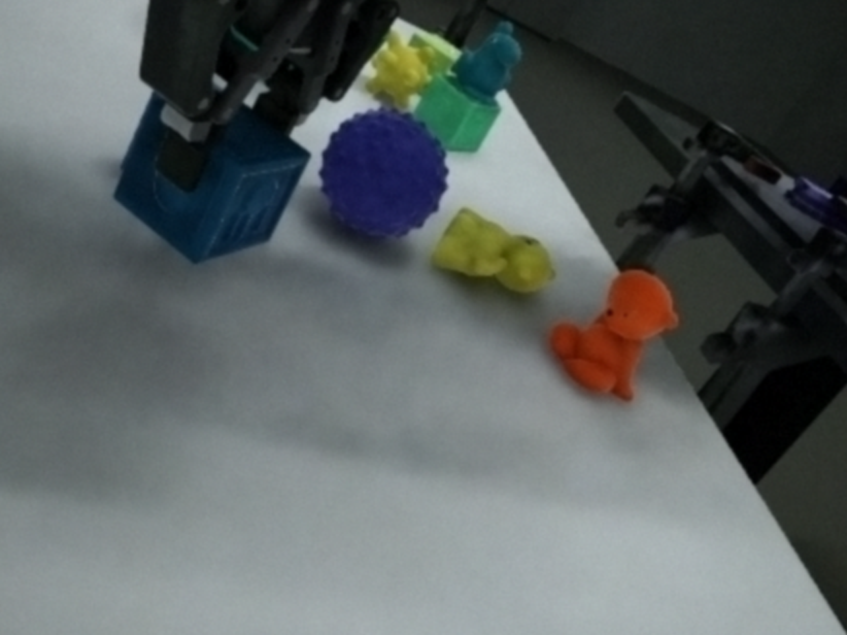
(1) the purple ball at pixel (x=401, y=169), width
a) 38 millimeters
b) 78 millimeters
Solution: b
(2) Work out how far the yellow toy at pixel (x=521, y=257) is from the camera's viewpoint.
a) 5015 millimeters
b) 2439 millimeters
c) 577 millimeters
d) 1186 millimeters
Solution: c
(3) Please report the distance between the lens and the red toy at pixel (x=612, y=334).
a) 546 millimeters
b) 950 millimeters
Solution: a
